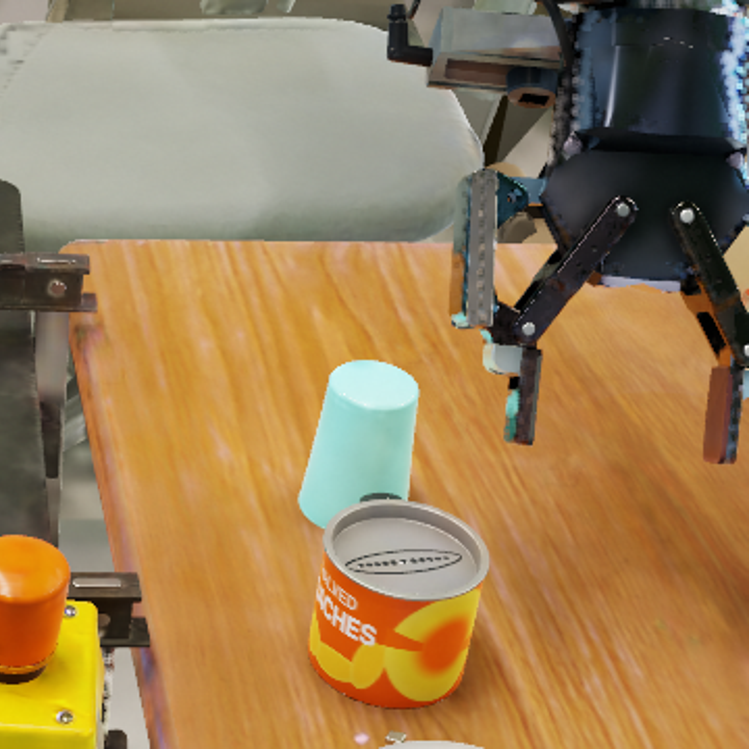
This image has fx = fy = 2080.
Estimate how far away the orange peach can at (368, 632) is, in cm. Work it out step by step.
Physical size ≈ 6.3 cm
Edges: (312, 621), (467, 652)
Size in the image = √((467 − 312)² + (652 − 621)²) = 158 px
Depth = focal length × physical size ÷ size in the image = 2080 × 6.3 ÷ 158 = 82.9 cm
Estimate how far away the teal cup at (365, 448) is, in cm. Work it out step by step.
Physical size ≈ 4.3 cm
Edges: (316, 435), (411, 460)
Size in the image = √((411 − 316)² + (460 − 435)²) = 98 px
Depth = focal length × physical size ÷ size in the image = 2080 × 4.3 ÷ 98 = 91.3 cm
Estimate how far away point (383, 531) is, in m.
0.844
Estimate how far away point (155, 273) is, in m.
1.115
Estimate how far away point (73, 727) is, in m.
0.732
